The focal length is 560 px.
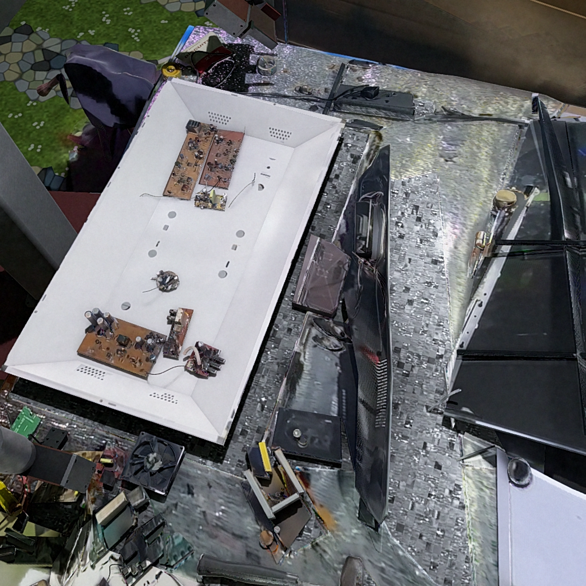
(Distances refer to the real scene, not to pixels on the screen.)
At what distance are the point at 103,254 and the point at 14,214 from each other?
0.207 m

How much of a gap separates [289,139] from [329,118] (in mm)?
98

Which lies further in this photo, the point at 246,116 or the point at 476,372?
the point at 246,116

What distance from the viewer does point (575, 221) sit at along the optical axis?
1075 millimetres

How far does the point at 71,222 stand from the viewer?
1607 millimetres

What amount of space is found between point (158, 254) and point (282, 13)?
83.1cm

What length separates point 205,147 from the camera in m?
1.227

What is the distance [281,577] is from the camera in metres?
0.853

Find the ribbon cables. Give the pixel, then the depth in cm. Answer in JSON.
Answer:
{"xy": [64, 568], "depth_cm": 87.7}

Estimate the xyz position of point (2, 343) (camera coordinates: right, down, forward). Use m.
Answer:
(-0.757, 0.130, 1.451)

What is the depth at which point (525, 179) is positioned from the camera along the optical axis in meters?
1.163

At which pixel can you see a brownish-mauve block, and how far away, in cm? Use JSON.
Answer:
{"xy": [325, 286], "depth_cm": 106.4}

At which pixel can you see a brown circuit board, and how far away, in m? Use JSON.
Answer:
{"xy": [104, 339], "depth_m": 1.036}

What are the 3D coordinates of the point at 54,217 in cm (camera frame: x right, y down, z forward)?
(-55.3, -17.4, 128.8)

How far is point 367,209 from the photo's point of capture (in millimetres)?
1102

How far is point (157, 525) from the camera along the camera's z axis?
35.09 inches

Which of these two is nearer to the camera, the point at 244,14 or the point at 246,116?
the point at 244,14

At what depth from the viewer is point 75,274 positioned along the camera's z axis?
1.065 meters

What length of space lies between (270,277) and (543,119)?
26.46 inches

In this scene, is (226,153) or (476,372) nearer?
(476,372)
